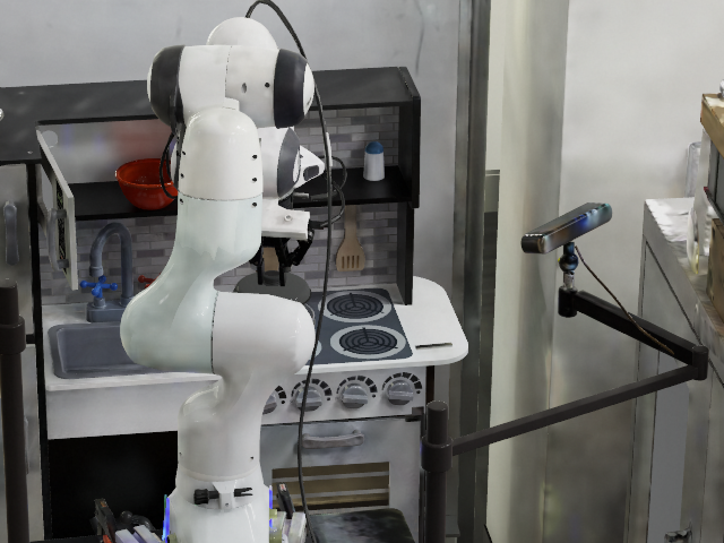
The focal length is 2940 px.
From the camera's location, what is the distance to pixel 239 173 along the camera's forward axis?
3.776 metres

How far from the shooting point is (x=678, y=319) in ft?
14.397

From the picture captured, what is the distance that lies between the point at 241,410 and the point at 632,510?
1.086 meters

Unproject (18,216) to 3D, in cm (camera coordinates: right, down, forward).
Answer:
(-50.5, -8.1, 431.8)

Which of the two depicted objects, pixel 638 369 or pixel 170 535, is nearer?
pixel 170 535

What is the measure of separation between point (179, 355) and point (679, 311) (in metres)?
0.894

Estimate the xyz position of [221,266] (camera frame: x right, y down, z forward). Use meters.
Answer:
(-0.182, -0.007, 3.805)

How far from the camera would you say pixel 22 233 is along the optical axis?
4330 millimetres

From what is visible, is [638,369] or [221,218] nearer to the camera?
[221,218]

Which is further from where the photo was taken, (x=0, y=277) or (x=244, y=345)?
(x=0, y=277)

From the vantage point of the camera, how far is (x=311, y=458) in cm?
457.8

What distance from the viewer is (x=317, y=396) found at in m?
4.515

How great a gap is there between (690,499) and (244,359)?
0.863m

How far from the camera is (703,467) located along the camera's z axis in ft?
14.040

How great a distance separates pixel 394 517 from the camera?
4245 mm

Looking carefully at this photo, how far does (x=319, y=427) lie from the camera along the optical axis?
14.949 ft

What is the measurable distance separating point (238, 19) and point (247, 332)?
43.5 centimetres
